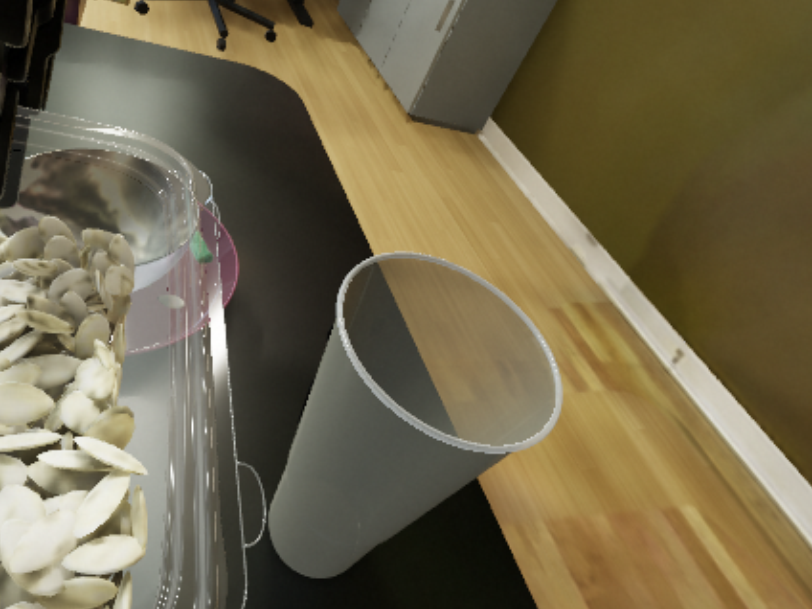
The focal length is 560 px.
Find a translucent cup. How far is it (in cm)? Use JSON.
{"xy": [470, 360], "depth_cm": 27.8}
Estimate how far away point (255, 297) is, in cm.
44.1
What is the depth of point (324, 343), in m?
0.432
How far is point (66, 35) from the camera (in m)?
0.633
